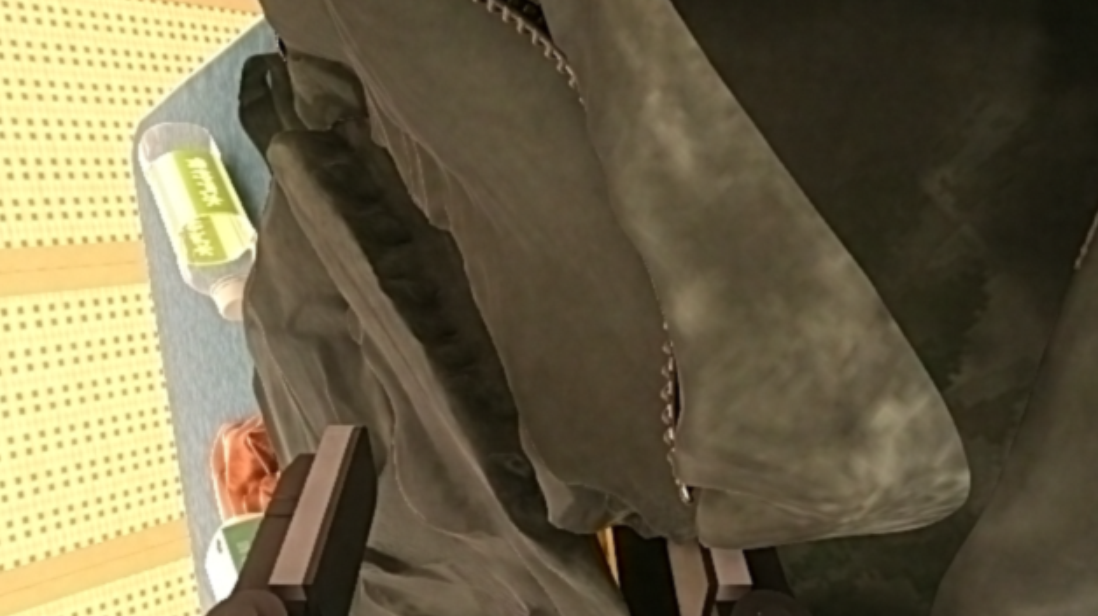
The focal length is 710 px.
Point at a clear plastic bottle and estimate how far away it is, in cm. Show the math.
Location: (204, 209)
Opposite edges: (163, 219), (232, 187)
Apparent size = √((232 - 163)² + (219 - 187)²) = 76 px
Actual size ≈ 5.4 cm
Depth = focal length · actual size / apparent size = 710 · 5.4 / 76 = 50.4 cm
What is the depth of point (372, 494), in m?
0.14
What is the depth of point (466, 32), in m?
0.10
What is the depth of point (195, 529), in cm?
83.0
